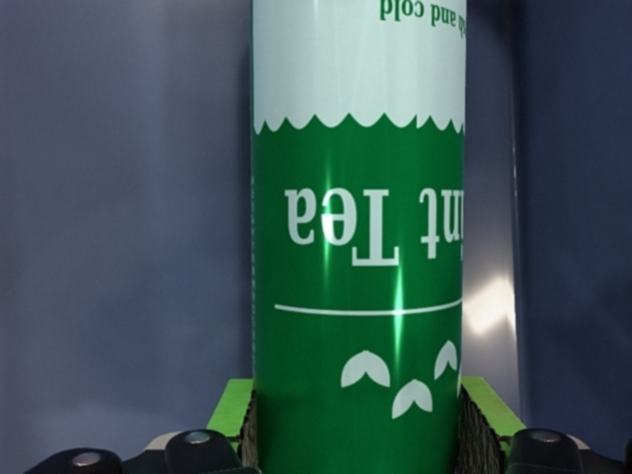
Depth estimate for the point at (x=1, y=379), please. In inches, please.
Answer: 6.5
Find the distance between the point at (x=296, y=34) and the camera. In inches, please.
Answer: 5.0
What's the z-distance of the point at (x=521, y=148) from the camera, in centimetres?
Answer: 18.9
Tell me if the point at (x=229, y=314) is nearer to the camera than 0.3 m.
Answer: Yes
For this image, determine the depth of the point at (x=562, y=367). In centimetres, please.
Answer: 18.0
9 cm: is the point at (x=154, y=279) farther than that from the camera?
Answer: Yes
